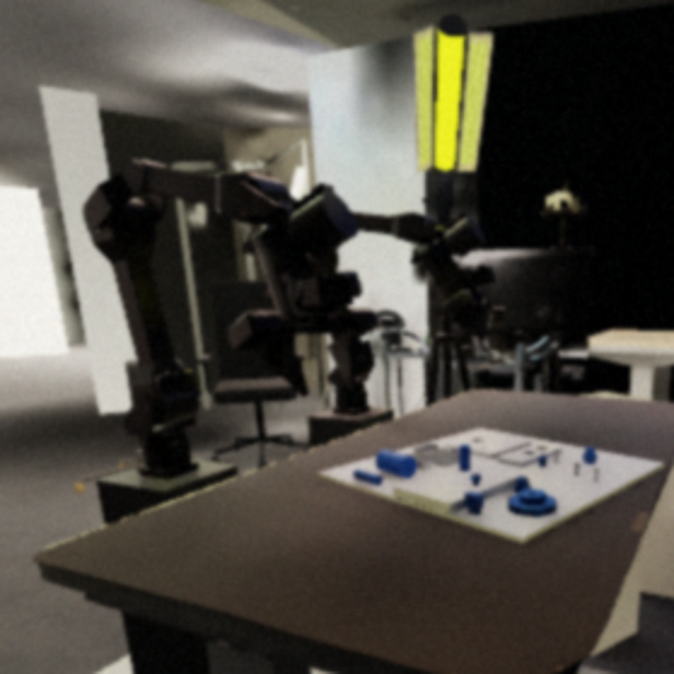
Prompt: I need to know: is the light stand near [467, 150] nearer the camera than the white task board near [576, 479] is? Yes or no?
Response: No.

Prompt: Next: the point at [643, 455] or the point at [80, 578], which is closer to the camera?
Response: point at [80, 578]

Prompt: How far is the point at [667, 646] from where the picture was taken in centimeters? Round it. Leave out the unit.
Response: 157

Prompt: Does the point at [293, 237] lie farther from the camera than the point at [564, 322]? Yes or no?
Response: No.

Prompt: distance camera the point at [568, 322]
In centimeters, please. Round it. Leave out the unit.
Response: 223

Prompt: Less than 40 cm from the camera: is that where the point at [163, 651] is? Yes or no?
Response: No.

Prompt: What's the as-the-crow-flies distance from the white task board near [576, 479] to the light stand near [467, 150] in centimeters? Round it. Leave out the unit.
Response: 83

Prompt: Measure how far the point at [80, 578] and the point at [568, 322] are from each other. In centimeters, please. Round it. Leave out the unit.
Response: 198

